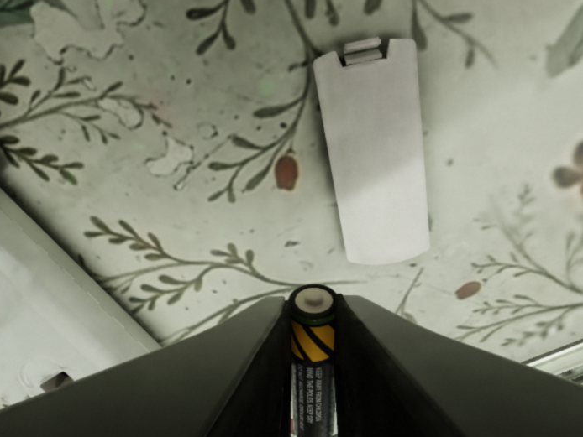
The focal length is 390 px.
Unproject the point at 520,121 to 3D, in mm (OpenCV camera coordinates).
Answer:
(62, -26, 105)

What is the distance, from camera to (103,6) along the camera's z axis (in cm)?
10.3

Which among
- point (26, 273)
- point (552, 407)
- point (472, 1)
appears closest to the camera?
point (552, 407)

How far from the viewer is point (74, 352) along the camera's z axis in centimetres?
12.1

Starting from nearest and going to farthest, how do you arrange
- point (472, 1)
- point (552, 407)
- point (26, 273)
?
point (552, 407), point (472, 1), point (26, 273)

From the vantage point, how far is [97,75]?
0.360ft

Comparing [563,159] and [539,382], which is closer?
[539,382]

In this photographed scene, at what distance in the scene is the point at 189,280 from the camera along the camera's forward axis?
0.133 m

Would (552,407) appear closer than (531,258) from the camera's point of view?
Yes

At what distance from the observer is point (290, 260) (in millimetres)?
127

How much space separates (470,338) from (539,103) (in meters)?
0.078

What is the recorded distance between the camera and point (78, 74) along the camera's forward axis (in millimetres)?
110

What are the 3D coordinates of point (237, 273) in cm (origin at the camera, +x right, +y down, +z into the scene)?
(-1.8, 1.9, 13.0)

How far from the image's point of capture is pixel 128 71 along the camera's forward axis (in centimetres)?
10.9

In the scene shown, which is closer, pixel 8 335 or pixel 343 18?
pixel 343 18

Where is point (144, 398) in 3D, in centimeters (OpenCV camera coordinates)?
(-0.9, 1.1, 2.5)

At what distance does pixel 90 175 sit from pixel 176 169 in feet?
0.088

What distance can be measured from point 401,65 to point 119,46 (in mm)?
73

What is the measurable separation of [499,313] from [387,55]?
0.091m

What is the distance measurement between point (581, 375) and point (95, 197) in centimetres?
18.0

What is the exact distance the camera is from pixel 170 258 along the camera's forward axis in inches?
5.13

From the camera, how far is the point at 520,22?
0.315 ft

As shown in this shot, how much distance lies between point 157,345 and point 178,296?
0.79 inches
